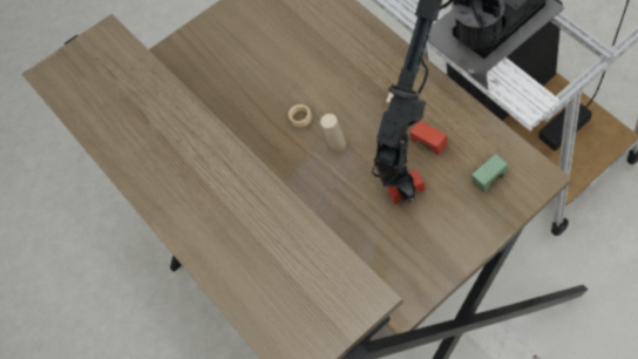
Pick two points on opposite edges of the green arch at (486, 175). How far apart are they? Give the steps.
Real size ≈ 6.5 cm
Endpoints: (476, 185), (503, 160)
Apparent size = √((503 − 476)² + (185 − 160)²) = 37 px
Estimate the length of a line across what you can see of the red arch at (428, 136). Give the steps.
Real size ≈ 6.6 cm
Endpoints: (413, 128), (445, 146)
Apparent size = √((445 − 413)² + (146 − 128)²) = 37 px
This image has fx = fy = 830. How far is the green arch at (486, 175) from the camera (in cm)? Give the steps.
Distance = focal length × real size / apparent size = 830 × 6.5 / 37 = 145.8 cm
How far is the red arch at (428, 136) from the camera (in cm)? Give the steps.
Distance = focal length × real size / apparent size = 830 × 6.6 / 37 = 148.1 cm
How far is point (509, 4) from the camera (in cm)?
158.0
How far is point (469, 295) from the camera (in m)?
1.52
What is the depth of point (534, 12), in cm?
164.0
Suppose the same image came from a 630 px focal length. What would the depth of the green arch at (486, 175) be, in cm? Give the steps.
Distance = focal length × real size / apparent size = 630 × 6.5 / 37 = 110.7 cm
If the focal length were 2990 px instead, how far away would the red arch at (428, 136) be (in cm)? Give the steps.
Distance = focal length × real size / apparent size = 2990 × 6.6 / 37 = 533.4 cm
